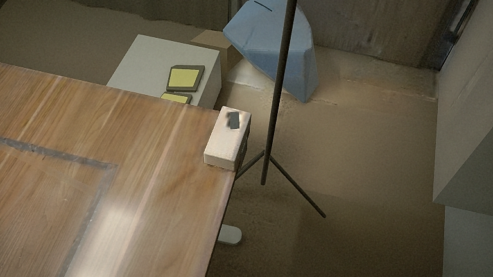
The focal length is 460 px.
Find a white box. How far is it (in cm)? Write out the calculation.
Pixel: (226, 147)
Opposite edges: (217, 166), (237, 109)
Size in the image = sqrt((237 - 217)^2 + (166 - 109)^2) = 60 px
Real size: about 14.4 cm
Depth = focal length * real size / size in the image = 460 * 14.4 / 60 = 110.4 cm
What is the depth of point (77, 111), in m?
1.117
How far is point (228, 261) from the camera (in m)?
1.799
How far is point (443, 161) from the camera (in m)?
1.941
